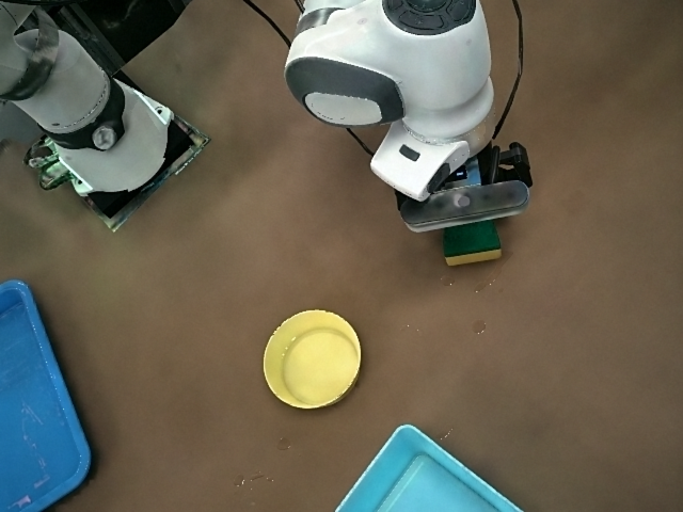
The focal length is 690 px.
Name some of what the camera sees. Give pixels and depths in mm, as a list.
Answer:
- yellow bowl (314, 353): 852 mm

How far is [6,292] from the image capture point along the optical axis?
988 millimetres

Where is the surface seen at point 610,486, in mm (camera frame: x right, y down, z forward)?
(284, 243, 723)

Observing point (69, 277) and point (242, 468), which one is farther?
point (69, 277)

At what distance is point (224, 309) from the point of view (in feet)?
3.02

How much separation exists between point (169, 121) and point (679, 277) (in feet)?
2.42

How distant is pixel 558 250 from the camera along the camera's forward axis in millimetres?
842

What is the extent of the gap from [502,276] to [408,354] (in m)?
0.15

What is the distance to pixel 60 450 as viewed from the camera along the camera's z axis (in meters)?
0.89

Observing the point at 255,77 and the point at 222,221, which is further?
the point at 255,77

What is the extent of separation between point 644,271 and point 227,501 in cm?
56.1

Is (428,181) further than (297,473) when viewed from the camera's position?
No

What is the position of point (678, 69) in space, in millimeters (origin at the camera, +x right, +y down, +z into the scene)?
(441, -244, 901)

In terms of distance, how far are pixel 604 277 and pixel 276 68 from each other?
1.906 ft

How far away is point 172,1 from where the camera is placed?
1173mm

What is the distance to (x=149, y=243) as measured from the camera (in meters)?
1.00

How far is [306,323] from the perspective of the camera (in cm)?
85.9

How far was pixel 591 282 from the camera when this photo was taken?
2.676 ft
